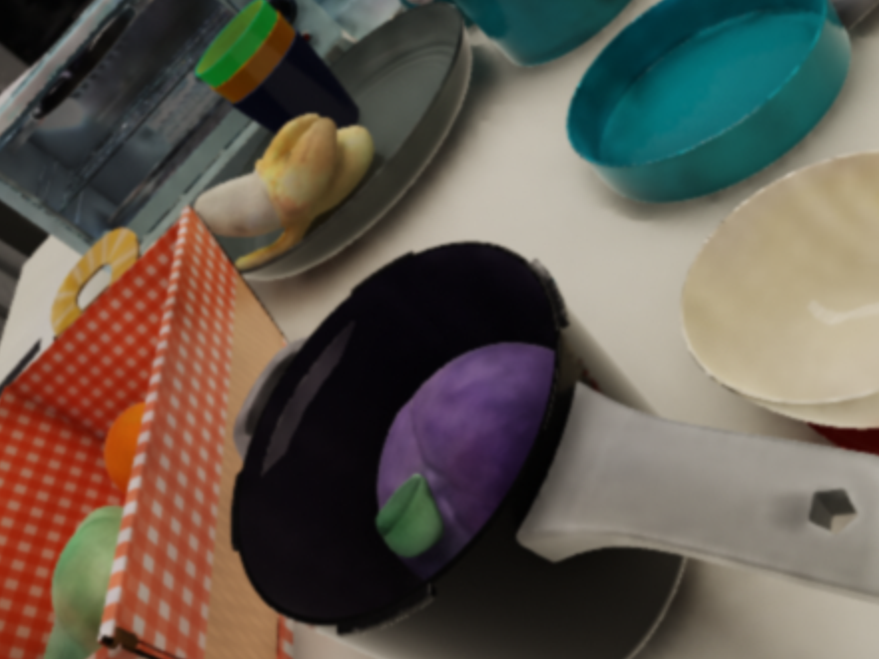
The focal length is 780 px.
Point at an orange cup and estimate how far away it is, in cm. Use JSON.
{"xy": [262, 58], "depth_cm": 56.2}
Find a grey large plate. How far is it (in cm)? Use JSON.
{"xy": [429, 38], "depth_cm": 60.4}
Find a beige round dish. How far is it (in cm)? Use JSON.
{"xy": [874, 275], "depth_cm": 22.4}
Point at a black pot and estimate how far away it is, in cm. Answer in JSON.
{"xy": [616, 522], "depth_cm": 15.5}
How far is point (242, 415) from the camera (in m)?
0.266
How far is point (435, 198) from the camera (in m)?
0.463
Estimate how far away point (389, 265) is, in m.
0.261
